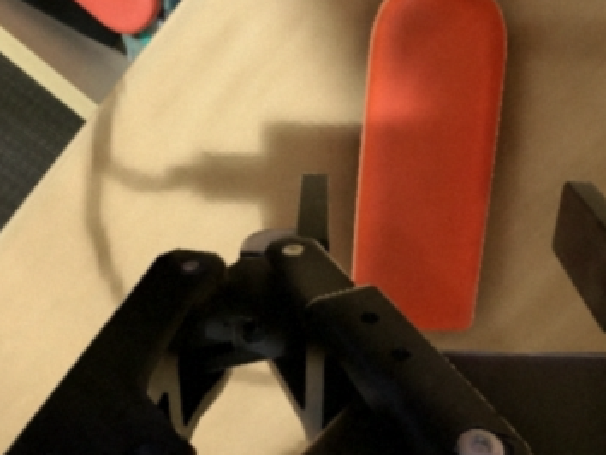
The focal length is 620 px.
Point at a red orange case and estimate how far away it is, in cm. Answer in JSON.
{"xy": [415, 189], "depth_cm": 19.2}
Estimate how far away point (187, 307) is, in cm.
10.3
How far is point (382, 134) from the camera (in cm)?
18.5
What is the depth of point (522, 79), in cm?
20.0
